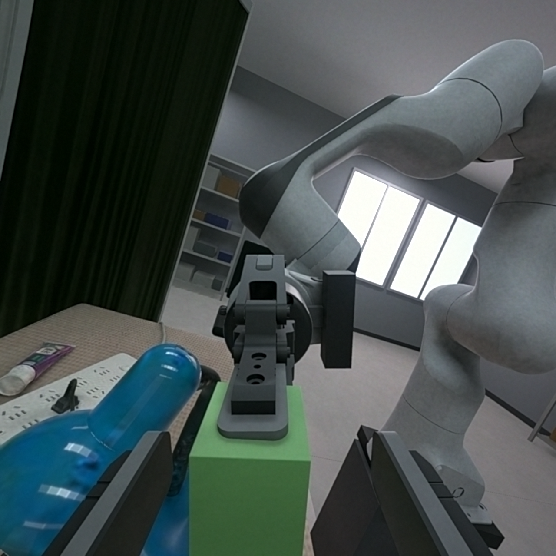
closest to cam between the point at (259,382) and the purple toothpaste tube @ (38,358)? -> the point at (259,382)
Of the point at (106,404) and the point at (185,230), which has the smaller depth? -> the point at (106,404)
Between the point at (391,544) and the point at (504,43), which is further from where the shot was taken? -> the point at (391,544)
What's the straight distance from the point at (106,404) over to the purple toothpaste tube @ (38,358) (centimetres)? -> 39.4 cm
